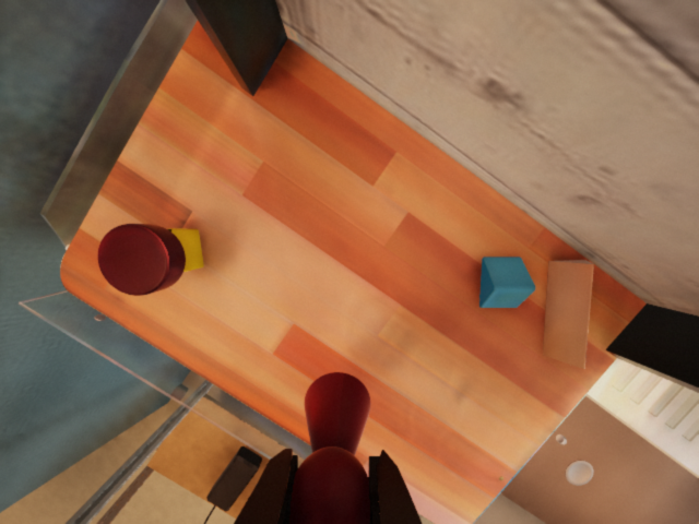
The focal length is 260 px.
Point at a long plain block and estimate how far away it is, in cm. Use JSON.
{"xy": [561, 323], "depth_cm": 18.8}
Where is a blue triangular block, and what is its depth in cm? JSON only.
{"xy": [512, 286], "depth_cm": 17.6}
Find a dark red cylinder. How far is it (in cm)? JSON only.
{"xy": [145, 269], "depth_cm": 14.9}
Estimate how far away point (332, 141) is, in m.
0.18
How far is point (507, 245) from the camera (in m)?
0.19
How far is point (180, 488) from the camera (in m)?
0.83
